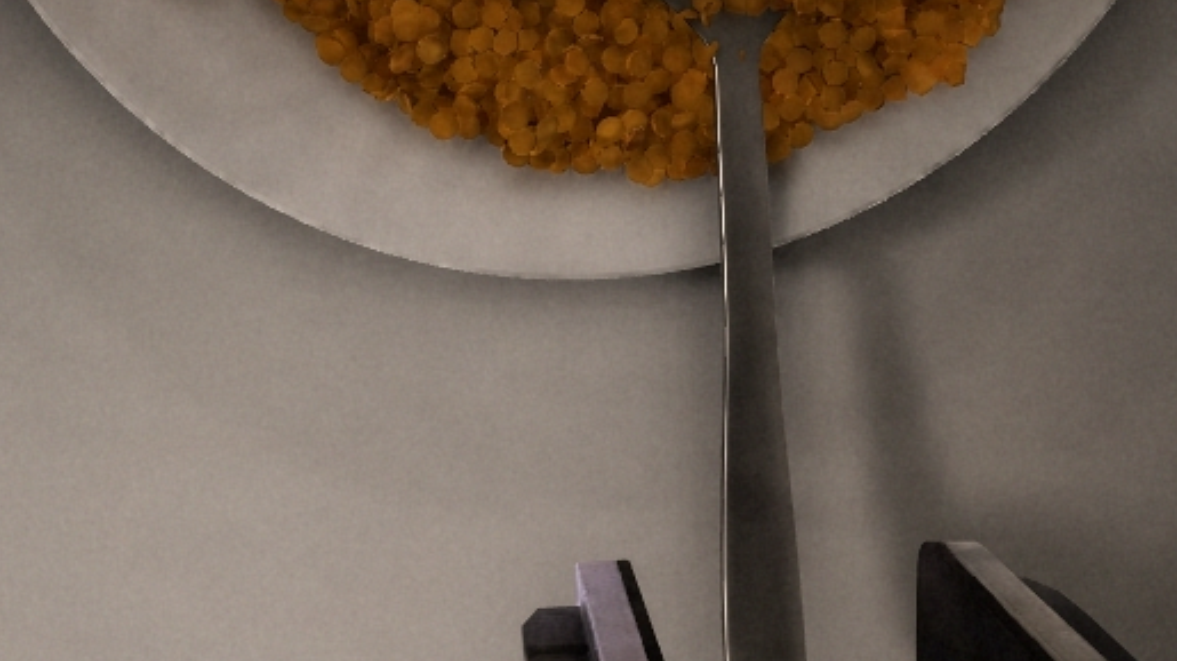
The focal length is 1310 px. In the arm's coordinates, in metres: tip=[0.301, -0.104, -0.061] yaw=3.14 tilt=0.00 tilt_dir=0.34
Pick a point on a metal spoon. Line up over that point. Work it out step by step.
Metal spoon: at (755, 380)
Where the gripper would land: (725, 535)
Error right in the image ≈ 0.006 m
Error up in the image ≈ 0.022 m
Image right, in the arm's axes = (cos(yaw), sin(yaw)) = (cos(3.14), sin(3.14)) = (-1.000, 0.002)
Image up, in the arm's axes = (-sin(yaw), cos(yaw)) = (-0.002, -1.000)
Move = error right * image right + error up * image up = 0.006 * (-1.000, 0.002) + 0.022 * (-0.002, -1.000) = (-0.006, -0.022) m
Target = tip + move = (0.301, -0.104) + (-0.006, -0.022) = (0.295, -0.126) m
Distance to move = sqrt((-0.006)^2 + (-0.022)^2) = 0.023 m
Lined up before the move (within 0.02 m)? 0.023 >= 0.02, so no
